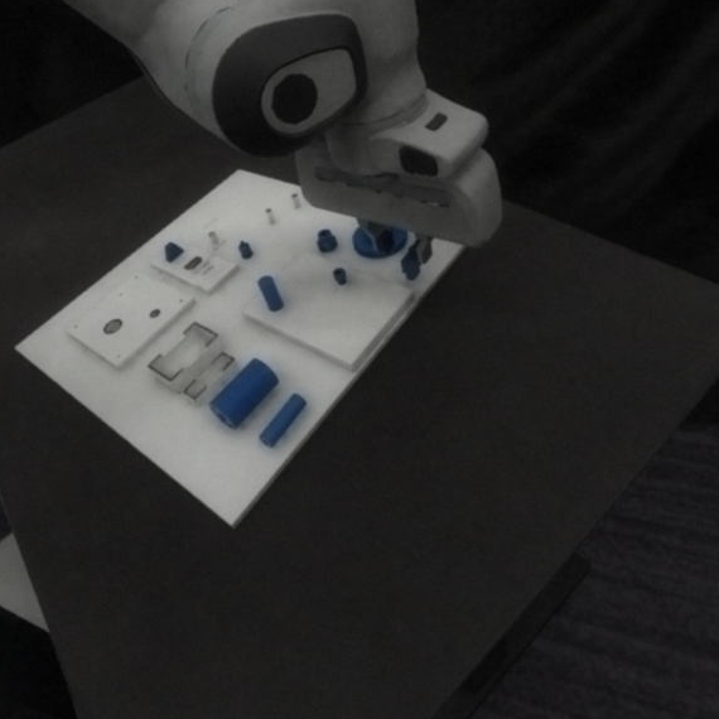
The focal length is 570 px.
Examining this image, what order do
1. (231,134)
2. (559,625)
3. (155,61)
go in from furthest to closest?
(559,625) → (155,61) → (231,134)

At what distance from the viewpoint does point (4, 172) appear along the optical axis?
3.193 feet

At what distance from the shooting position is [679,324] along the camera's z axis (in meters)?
0.510

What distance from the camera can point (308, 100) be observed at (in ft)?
1.141

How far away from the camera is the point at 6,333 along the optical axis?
2.231 ft

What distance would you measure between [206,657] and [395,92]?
1.378 feet

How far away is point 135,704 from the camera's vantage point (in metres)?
0.410

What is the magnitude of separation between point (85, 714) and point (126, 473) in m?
0.178

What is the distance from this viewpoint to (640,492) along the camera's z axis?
119.6cm

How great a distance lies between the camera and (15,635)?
681mm

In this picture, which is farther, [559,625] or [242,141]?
[559,625]

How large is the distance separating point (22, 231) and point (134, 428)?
0.495m

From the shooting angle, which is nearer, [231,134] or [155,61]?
[231,134]

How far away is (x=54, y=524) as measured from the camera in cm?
50.4

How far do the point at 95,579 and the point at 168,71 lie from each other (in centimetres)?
39.4

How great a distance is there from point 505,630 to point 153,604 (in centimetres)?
25.2

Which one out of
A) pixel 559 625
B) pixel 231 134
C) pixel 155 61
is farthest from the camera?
pixel 559 625

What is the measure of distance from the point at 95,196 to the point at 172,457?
0.549m

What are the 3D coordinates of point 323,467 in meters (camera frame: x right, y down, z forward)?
(-0.034, 0.078, 0.490)

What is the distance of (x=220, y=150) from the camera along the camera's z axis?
2.846 feet

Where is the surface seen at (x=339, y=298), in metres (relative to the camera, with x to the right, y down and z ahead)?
(-0.024, -0.074, 0.578)

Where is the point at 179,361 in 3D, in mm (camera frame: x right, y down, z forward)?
(-188, -10, 580)
